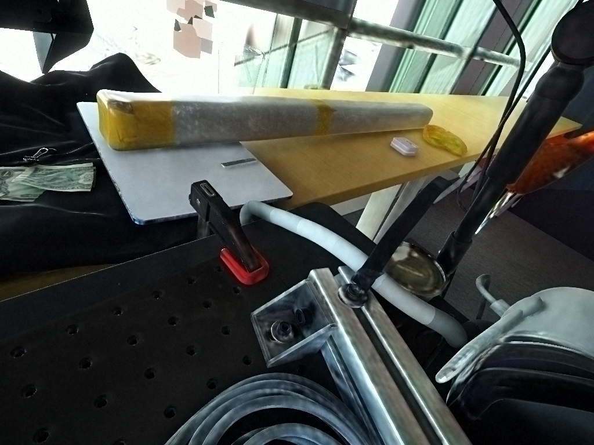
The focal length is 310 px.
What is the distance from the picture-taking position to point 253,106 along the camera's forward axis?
0.479 m

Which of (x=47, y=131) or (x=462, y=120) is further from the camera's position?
(x=462, y=120)

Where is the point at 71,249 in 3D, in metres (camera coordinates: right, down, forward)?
(-0.192, 0.023, 0.264)

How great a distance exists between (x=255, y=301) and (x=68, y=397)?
11.9 centimetres

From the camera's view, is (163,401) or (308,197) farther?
(308,197)

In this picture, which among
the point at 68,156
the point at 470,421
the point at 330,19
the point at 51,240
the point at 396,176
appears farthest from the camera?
the point at 330,19

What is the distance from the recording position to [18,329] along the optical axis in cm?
19.0

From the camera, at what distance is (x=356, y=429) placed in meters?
0.168

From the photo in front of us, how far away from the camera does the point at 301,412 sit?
0.183m

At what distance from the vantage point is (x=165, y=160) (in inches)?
15.74

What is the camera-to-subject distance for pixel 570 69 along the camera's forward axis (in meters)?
0.197

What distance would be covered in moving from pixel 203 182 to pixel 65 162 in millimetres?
203

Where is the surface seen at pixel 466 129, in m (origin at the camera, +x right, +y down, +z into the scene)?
(0.577, -0.318, 1.058)

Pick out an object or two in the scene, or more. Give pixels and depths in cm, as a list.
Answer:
- banknote (58,178): 33.1 cm
- coiled grey cable (264,387): 17.4 cm
- long roll (141,113): 37.3 cm

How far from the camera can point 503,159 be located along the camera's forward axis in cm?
23.7

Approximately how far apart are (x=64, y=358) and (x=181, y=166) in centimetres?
26.9

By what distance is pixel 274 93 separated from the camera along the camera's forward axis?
82.5 cm

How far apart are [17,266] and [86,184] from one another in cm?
11.6
